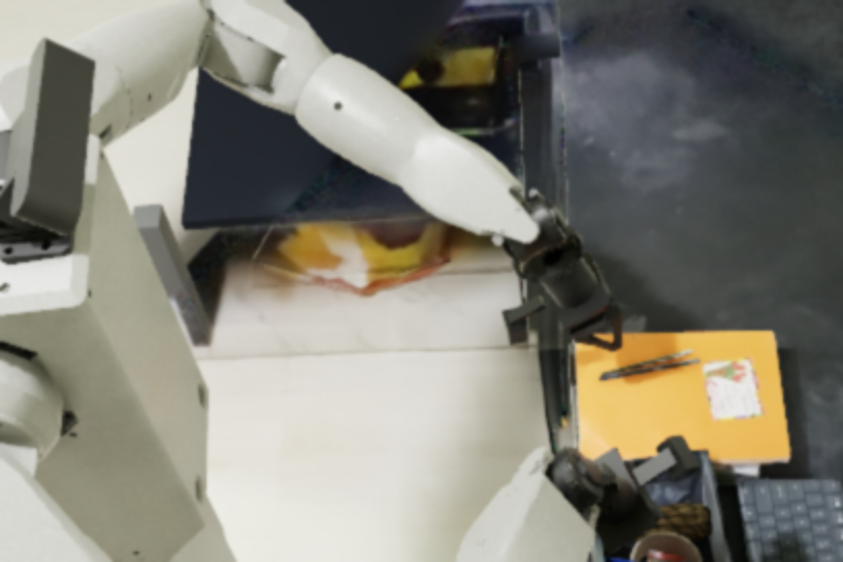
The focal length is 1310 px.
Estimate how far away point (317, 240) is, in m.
3.041
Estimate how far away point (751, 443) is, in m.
1.665
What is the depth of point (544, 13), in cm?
273.8
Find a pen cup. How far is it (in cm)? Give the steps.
Location: (684, 548)
Edges: (638, 542), (702, 561)
Size in the image = √((702 − 638)² + (561 − 542)²) = 67 px
Actual size ≈ 7.8 cm
Depth = focal length × actual size / size in the image = 1310 × 7.8 / 67 = 152.5 cm
